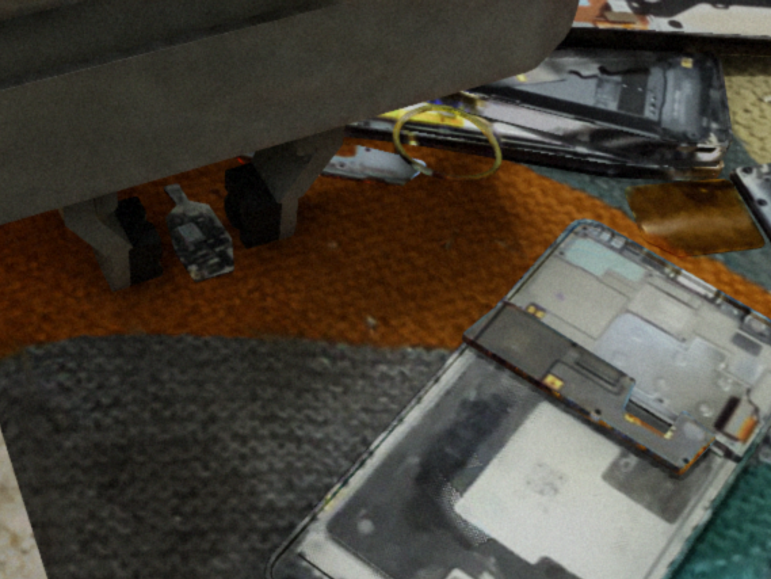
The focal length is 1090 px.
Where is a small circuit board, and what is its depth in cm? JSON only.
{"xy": [203, 228], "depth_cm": 31.2}
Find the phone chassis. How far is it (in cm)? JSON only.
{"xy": [430, 544], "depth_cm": 25.7}
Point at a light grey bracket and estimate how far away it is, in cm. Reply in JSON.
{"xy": [362, 163], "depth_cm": 33.1}
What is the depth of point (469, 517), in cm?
26.2
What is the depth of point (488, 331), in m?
0.290
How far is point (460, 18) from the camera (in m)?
0.259
